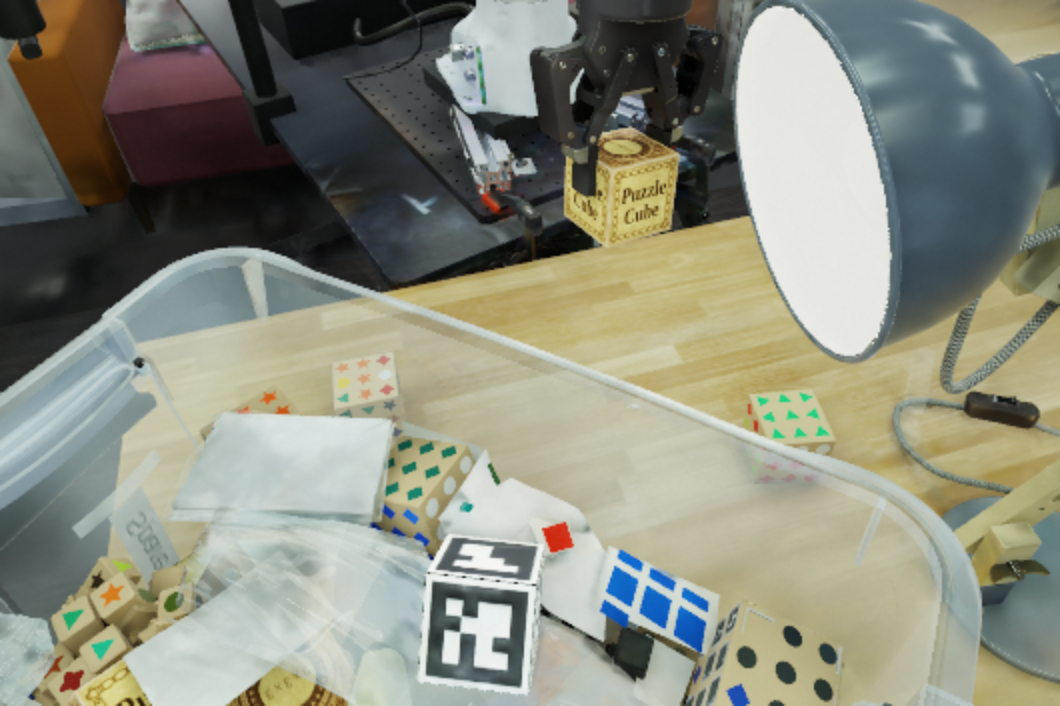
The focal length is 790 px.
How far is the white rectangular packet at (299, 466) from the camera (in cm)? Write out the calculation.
True size ≈ 12.4 cm
Opposite edges: (184, 464), (387, 468)
Size in the image = √((387 − 184)² + (468 − 464)²) = 203 px
Distance from the camera = focal length × true size / size in the image = 790 × 12.4 / 203 = 48.3 cm
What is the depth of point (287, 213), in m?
2.266
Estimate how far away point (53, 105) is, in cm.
185.5
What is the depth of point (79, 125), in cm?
190.0
